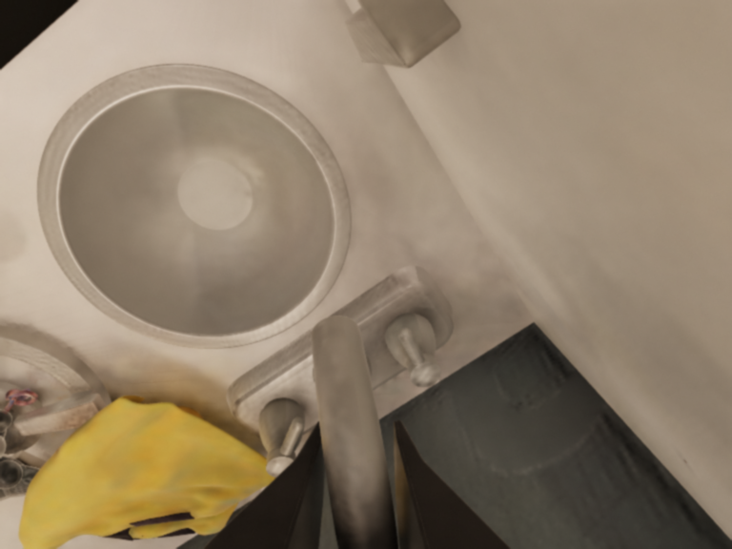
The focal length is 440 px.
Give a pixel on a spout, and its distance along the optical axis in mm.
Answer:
[351, 508], 128 mm

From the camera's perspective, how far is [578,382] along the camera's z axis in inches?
10.25

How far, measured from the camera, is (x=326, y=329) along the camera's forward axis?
6.58 inches

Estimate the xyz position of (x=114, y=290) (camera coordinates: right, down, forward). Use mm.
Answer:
(-147, 9, 259)

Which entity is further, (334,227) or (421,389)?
(421,389)

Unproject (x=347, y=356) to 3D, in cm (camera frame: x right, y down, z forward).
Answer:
(-0.6, 2.9, 15.3)

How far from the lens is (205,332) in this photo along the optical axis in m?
0.275

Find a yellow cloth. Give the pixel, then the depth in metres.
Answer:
(133, 441), 0.263 metres

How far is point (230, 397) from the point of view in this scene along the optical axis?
0.951 ft

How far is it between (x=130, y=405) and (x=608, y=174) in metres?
0.266

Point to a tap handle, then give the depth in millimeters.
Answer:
(403, 341), 226 millimeters

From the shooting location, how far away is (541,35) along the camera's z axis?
0.233 ft

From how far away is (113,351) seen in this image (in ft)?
0.886

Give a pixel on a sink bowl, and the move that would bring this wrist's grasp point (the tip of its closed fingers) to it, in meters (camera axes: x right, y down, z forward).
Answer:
(161, 159), offset (-0.124, -0.133, 0.104)

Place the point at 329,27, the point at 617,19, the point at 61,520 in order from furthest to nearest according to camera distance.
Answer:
the point at 61,520 > the point at 329,27 > the point at 617,19

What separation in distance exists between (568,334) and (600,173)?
0.154m

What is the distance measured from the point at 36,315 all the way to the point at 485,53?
27.4 cm

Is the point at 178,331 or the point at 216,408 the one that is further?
the point at 216,408

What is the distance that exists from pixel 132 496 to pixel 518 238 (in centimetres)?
27.6

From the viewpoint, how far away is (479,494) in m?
0.246

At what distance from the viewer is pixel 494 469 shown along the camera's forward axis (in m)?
0.251
